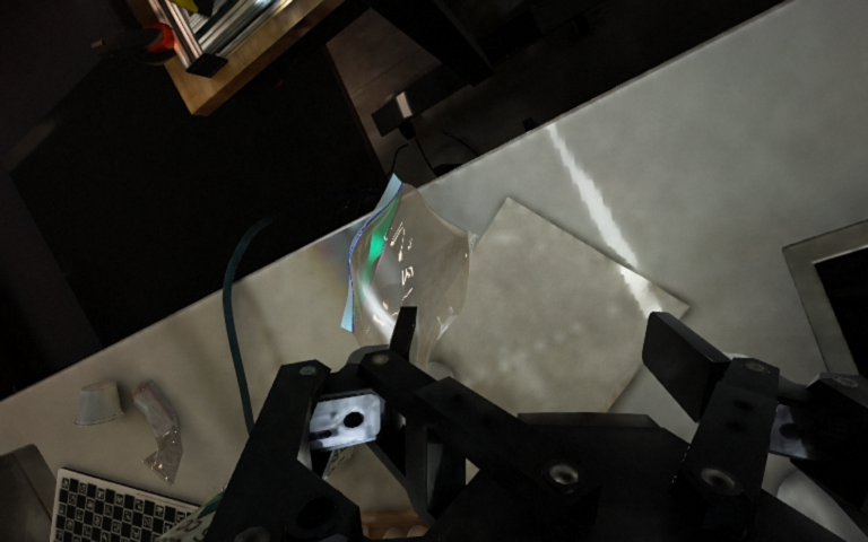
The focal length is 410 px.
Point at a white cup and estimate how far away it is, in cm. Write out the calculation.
Pixel: (98, 412)
Edges: (90, 383), (100, 423)
Span in pixels = √((100 - 90)² + (423 - 383)²) = 41 px
True span ≈ 5.8 cm
Depth = focal length · true span / span in pixels = 410 · 5.8 / 41 = 58.0 cm
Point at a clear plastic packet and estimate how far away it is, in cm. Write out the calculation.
Pixel: (141, 398)
Edges: (149, 377), (167, 484)
Span in pixels = √((167 - 149)² + (484 - 377)²) = 109 px
True span ≈ 13.8 cm
Depth = focal length · true span / span in pixels = 410 · 13.8 / 109 = 51.9 cm
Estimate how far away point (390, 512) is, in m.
0.464
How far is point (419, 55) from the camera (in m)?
1.185
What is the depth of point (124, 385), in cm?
56.7
